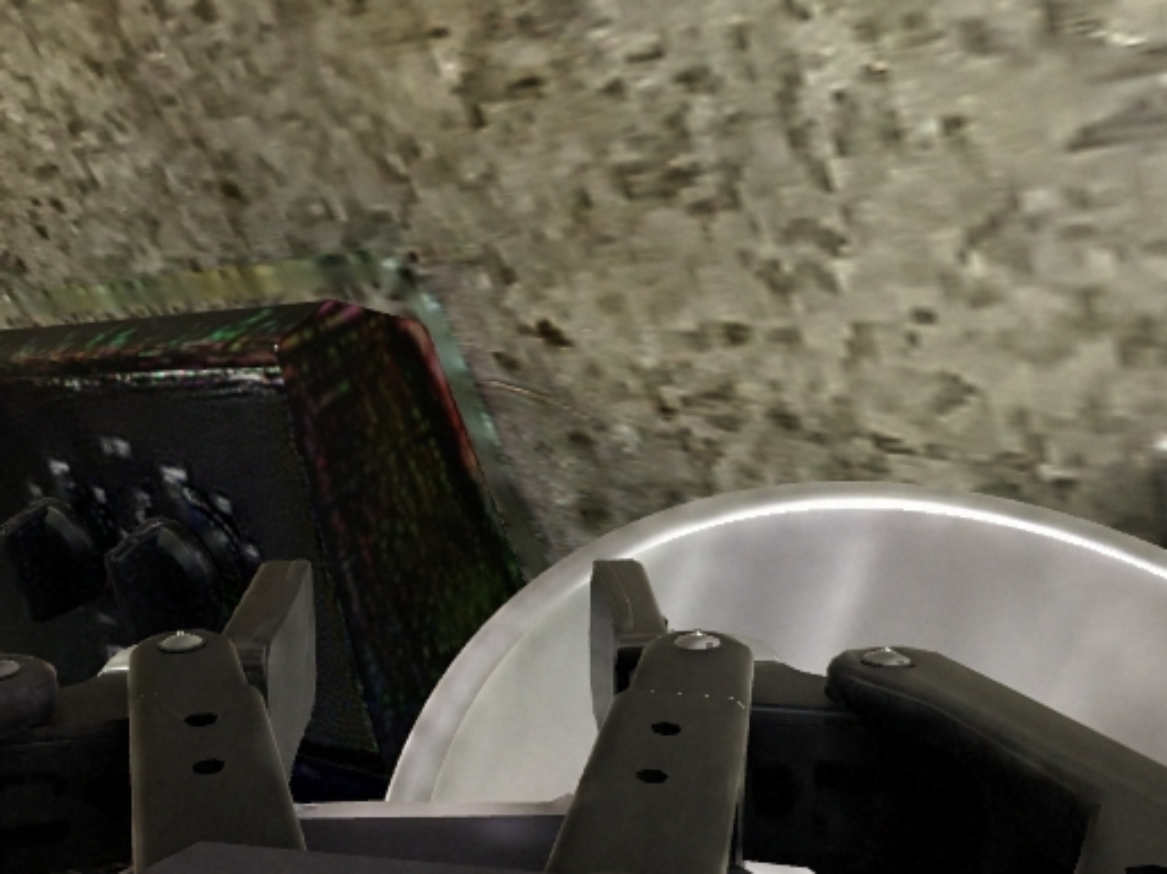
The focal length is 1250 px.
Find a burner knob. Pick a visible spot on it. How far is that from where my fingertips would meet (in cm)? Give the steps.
Where the fingertips would meet: at (452, 624), depth ≈ 18.3 cm
Burner knob: at (164, 586), depth ≈ 42.3 cm
Forward = object depth - fingertip depth = 42.3 - 18.3 = 24.0 cm
Right of the fingertips ≈ -10.1 cm
Down from the fingertips ≈ 2.7 cm
Distance = √(forward² + right² + down²) = √(24.0² + (-10.1)² + 2.7²) = 26.2 cm
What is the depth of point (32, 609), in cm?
47.0
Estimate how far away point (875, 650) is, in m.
0.134
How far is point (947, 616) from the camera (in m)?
0.282
